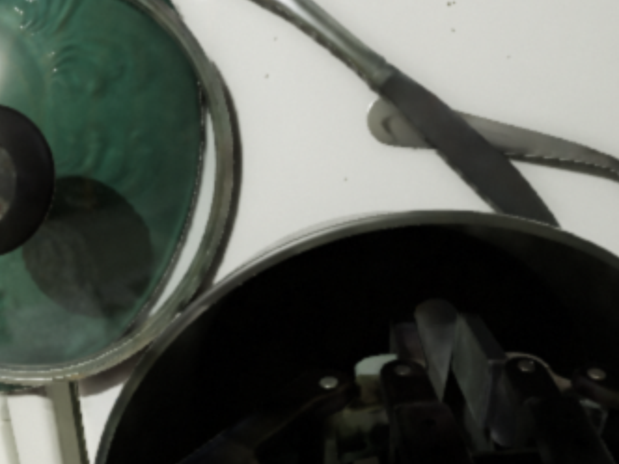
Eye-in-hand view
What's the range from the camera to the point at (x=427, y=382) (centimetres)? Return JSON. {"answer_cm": 11.2}
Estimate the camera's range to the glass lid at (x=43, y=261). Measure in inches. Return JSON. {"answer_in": 7.3}
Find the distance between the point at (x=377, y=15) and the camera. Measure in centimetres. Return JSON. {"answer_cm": 21.6}
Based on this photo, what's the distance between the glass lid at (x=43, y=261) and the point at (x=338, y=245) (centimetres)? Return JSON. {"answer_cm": 12.1}
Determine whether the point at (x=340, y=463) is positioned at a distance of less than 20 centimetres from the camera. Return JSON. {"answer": true}
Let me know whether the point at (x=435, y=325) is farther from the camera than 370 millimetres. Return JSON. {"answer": false}
